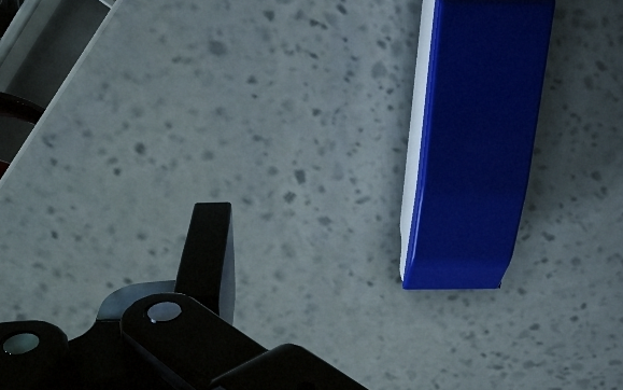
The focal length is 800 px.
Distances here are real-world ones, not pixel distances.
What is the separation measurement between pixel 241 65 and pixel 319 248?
0.069m

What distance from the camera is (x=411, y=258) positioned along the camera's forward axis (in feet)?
0.814

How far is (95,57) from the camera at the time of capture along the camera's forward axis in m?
0.247

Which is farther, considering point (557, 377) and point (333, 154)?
point (557, 377)

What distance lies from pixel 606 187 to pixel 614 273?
0.113 ft

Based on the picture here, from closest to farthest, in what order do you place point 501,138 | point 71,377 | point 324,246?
point 71,377, point 501,138, point 324,246

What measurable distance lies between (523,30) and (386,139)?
6.1 centimetres

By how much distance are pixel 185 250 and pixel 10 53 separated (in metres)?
0.261

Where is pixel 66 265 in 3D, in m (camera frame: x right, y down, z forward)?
(-0.085, 0.024, 0.276)

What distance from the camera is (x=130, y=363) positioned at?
111mm

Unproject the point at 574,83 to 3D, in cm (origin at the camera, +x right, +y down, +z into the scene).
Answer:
(8.3, -3.5, 25.8)

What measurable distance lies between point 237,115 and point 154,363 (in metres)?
0.158

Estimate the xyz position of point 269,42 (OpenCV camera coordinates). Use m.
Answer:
(-0.013, -0.047, 0.247)

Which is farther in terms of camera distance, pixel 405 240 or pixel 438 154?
pixel 405 240

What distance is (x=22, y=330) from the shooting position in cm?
10.9

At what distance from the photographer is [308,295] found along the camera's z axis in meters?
0.286

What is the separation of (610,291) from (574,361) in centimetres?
3.2

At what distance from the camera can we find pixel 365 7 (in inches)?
9.62

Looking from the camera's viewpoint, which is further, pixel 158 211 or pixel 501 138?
pixel 158 211

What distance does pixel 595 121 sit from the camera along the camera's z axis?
0.263 m

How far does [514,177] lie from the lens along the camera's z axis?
0.235 meters

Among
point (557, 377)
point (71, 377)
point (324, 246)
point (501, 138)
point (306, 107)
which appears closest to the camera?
point (71, 377)

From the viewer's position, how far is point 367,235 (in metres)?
0.277
